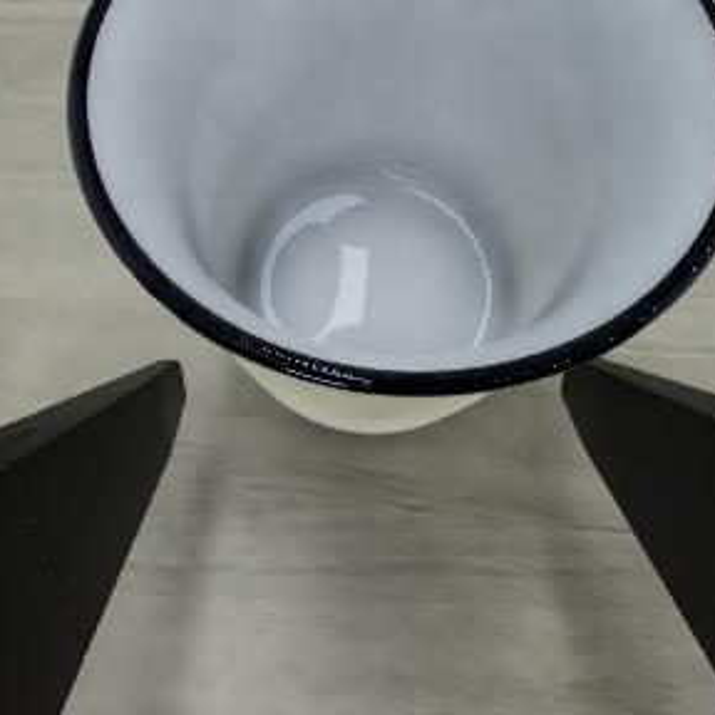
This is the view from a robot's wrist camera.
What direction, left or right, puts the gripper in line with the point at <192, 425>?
Left
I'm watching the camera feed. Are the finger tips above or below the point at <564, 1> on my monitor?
Below
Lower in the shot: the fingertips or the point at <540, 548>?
The point at <540, 548>
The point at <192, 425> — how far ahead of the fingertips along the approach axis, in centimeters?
2.0 cm
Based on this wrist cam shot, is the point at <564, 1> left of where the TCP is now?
No
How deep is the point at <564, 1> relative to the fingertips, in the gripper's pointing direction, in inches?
0.3 in
